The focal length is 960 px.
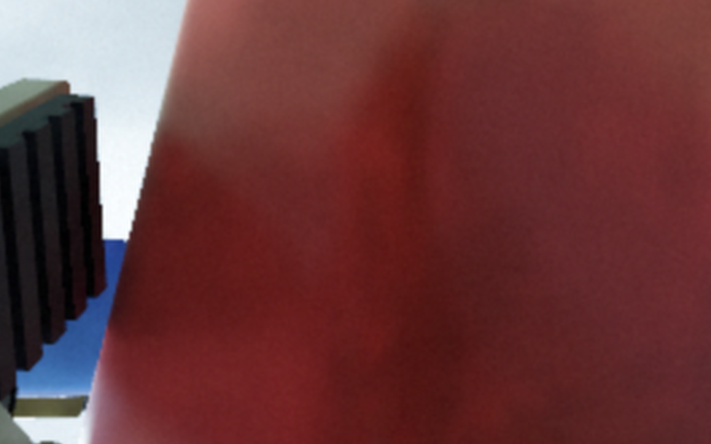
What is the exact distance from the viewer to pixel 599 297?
0.07m

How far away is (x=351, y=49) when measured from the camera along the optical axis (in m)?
0.07

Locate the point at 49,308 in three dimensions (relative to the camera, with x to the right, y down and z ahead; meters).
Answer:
(-0.025, 0.007, 0.088)

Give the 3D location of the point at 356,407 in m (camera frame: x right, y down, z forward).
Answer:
(0.000, 0.012, 0.066)

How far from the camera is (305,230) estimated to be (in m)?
0.07

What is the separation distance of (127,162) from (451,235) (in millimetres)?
211

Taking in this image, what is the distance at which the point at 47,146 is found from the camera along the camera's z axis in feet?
0.28

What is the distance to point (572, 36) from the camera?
2.75 inches

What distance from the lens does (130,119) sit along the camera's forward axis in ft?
0.68

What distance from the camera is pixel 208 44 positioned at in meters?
0.09

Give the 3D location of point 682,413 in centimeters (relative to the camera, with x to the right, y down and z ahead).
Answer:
(2.2, 1.3, 6.5)

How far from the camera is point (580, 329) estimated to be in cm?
6.6

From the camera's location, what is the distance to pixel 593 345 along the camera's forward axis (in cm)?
6.6
